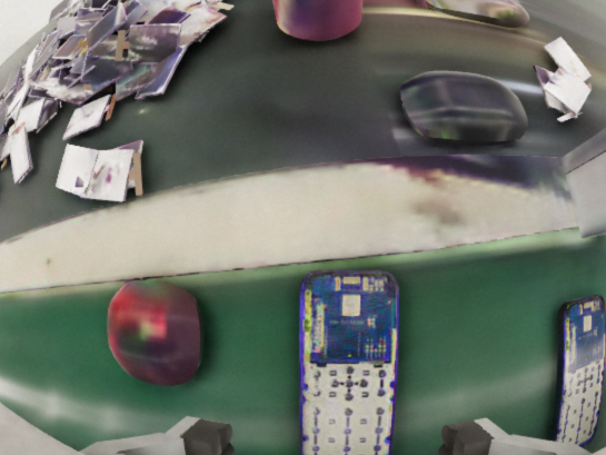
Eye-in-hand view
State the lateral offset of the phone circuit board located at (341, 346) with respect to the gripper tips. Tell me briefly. Best guess: 0.1 in right.
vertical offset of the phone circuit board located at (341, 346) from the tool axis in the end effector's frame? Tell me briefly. Nudge it 0.9 in up.
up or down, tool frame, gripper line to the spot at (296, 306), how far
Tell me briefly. Estimate: 1.7 in up.
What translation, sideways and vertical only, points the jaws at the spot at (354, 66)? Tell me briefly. Shift 0.6 in right and 7.7 in up.
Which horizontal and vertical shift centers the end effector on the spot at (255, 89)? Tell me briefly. 2.0 in left and 7.0 in up, roughly.
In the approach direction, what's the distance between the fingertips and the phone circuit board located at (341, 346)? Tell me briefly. 2.3 in or so.
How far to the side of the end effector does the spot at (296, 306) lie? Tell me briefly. It's 0.8 in left.
